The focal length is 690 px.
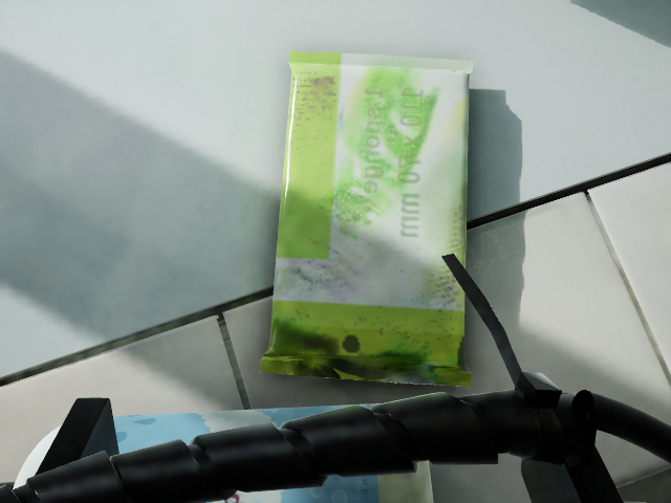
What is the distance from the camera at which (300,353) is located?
0.25m

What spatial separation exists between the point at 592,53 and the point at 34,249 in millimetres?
244

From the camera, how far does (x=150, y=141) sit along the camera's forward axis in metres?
0.28

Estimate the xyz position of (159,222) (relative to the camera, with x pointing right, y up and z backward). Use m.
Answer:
(-0.070, 0.012, -0.276)

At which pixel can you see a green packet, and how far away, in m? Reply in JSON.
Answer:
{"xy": [390, 283], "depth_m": 0.253}

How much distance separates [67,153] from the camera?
0.28 m

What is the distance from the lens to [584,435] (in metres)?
0.11

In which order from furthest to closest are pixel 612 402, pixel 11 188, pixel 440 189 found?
pixel 11 188 → pixel 440 189 → pixel 612 402

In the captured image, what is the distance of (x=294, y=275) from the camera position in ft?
0.83

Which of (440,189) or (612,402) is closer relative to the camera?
(612,402)

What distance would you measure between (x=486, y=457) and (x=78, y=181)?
22.6cm

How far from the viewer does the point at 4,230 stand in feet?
0.91

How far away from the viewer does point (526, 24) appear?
0.29 meters

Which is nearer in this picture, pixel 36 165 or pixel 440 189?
pixel 440 189

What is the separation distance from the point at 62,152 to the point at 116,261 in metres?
0.05

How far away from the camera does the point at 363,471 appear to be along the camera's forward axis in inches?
3.95

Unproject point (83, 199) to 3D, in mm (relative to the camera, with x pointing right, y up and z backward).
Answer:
(-102, 21, -279)

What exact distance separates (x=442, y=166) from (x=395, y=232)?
1.25 inches
